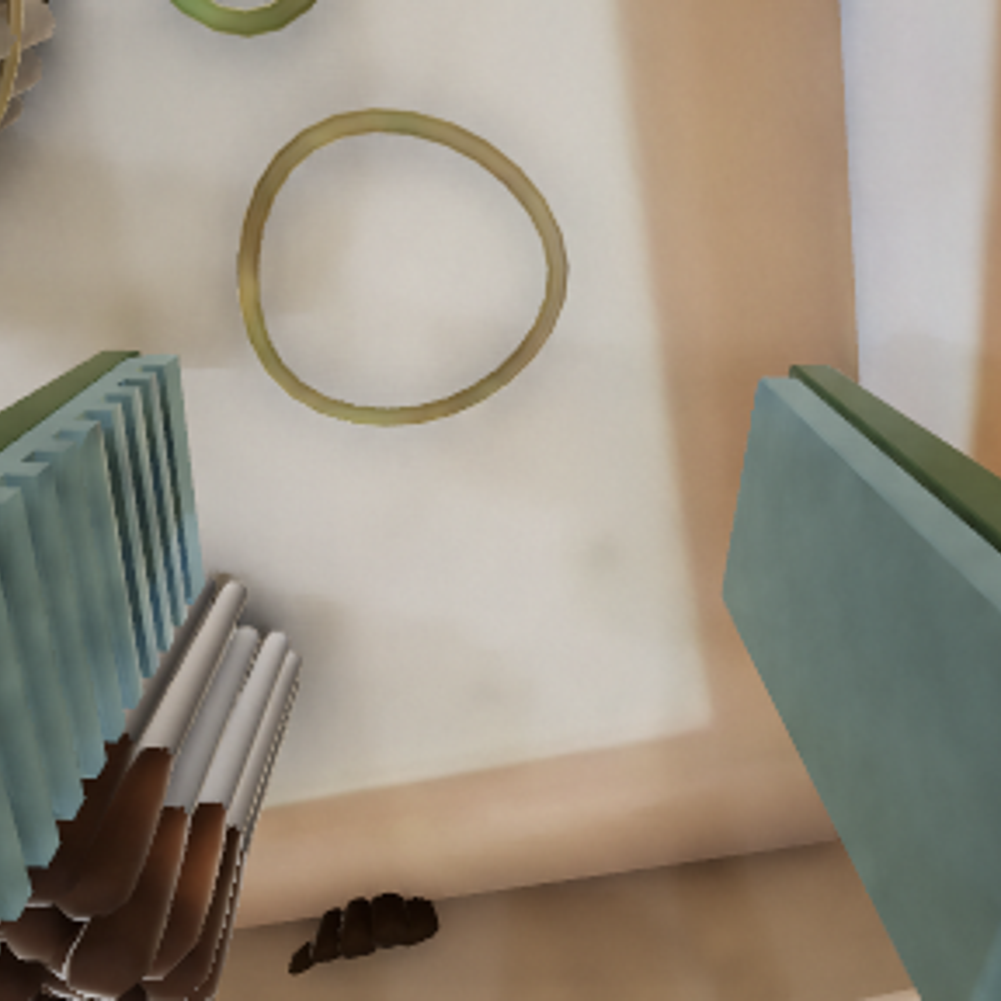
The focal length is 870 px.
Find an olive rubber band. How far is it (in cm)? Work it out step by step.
Position in the image: (251, 314)
Opposite edges: (236, 267), (569, 267)
Size in the image = 569 - 236 = 333 px
Physical size ≈ 4.3 cm
Depth = focal length * physical size / size in the image = 870 * 4.3 / 333 = 11.2 cm
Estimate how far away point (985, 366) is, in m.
0.10
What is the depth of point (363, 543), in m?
0.13
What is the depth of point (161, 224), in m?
0.11
